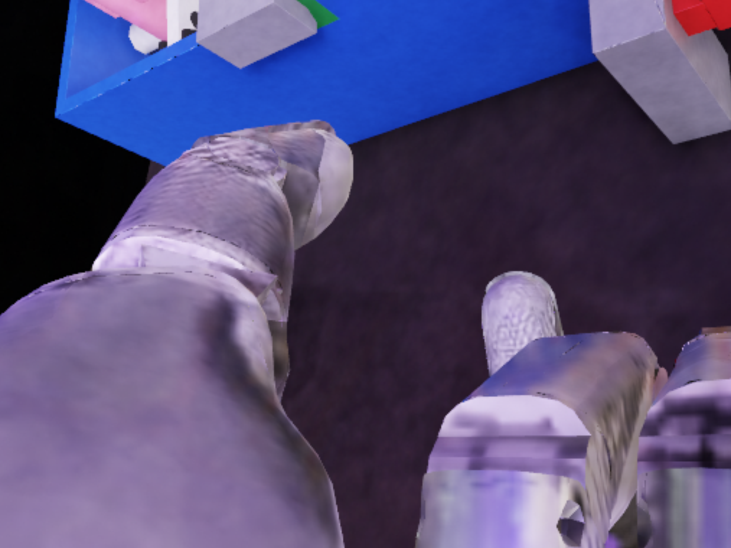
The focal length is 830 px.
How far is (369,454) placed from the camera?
39.4 centimetres

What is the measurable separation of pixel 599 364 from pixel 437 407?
298mm

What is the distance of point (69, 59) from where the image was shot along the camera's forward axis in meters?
0.429

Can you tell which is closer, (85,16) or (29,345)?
(29,345)

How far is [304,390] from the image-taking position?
1.408ft

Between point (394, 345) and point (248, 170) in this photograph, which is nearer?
point (248, 170)

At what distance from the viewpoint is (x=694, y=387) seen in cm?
6.1

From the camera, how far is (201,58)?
1.217ft

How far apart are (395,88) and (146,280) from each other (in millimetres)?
332

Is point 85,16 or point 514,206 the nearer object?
point 514,206

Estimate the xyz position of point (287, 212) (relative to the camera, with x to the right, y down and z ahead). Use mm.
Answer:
(-10, -8, 109)

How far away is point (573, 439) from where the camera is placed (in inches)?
2.85

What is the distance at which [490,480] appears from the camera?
0.068 m

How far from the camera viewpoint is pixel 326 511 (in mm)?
61

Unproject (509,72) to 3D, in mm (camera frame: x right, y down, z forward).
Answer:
(66, -92, 382)

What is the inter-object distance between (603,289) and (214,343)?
29.4 cm

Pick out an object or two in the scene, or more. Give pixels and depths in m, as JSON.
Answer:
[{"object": "grey slab", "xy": [247, 31], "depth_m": 0.335}]

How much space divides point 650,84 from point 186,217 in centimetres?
24.3
